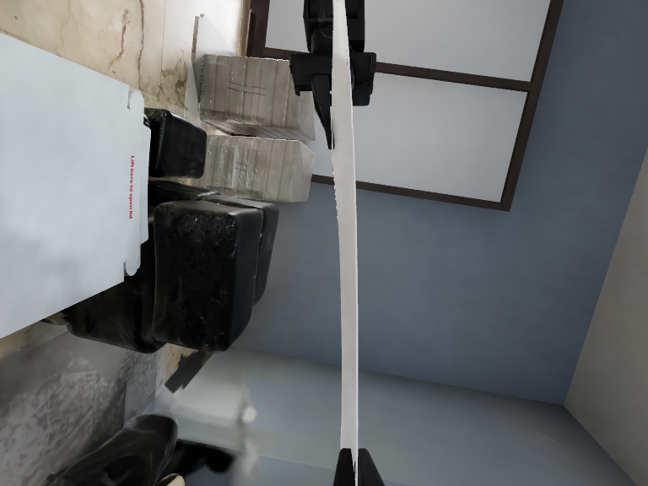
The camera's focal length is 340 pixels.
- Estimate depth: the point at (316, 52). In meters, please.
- I'd say 0.397 m.
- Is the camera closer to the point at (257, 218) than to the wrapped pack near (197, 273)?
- no
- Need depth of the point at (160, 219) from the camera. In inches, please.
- That's 33.4 in.
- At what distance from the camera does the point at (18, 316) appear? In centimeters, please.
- The camera is 46.0 cm from the point at (18, 316).
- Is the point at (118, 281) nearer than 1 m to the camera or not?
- yes
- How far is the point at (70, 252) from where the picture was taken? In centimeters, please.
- That's 53.2 cm.
